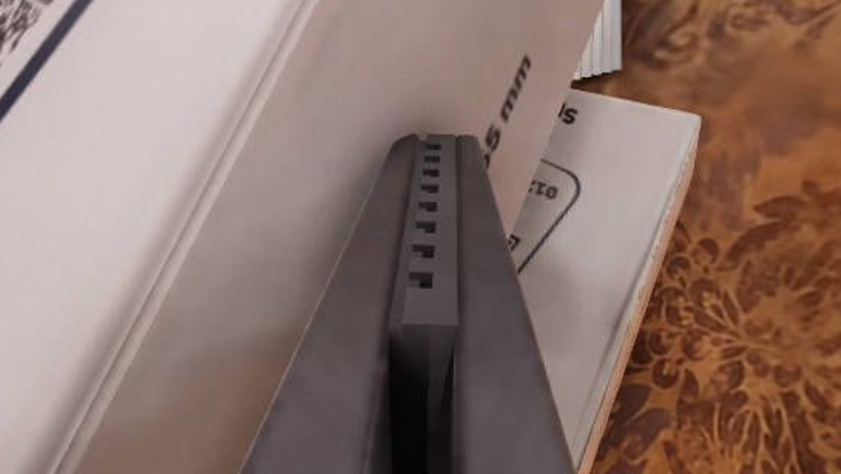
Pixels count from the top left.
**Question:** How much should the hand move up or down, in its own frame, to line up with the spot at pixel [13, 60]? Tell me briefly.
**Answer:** A correction of 2.1 cm up.

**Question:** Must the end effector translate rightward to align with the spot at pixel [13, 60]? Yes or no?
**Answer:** no

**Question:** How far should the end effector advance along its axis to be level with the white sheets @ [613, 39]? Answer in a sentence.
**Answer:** It's 17.2 cm.

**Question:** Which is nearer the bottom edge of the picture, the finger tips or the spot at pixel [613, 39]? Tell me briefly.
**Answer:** The finger tips are nearer the bottom of the picture than the spot at pixel [613, 39].

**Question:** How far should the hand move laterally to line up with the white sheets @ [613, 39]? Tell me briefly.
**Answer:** 8.1 cm to the right, more or less.

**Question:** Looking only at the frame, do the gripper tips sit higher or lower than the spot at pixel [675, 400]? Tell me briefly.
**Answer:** The gripper tips are higher in the frame.

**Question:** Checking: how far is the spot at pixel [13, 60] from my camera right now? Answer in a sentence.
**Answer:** It's roughly 7.0 cm from the lens.

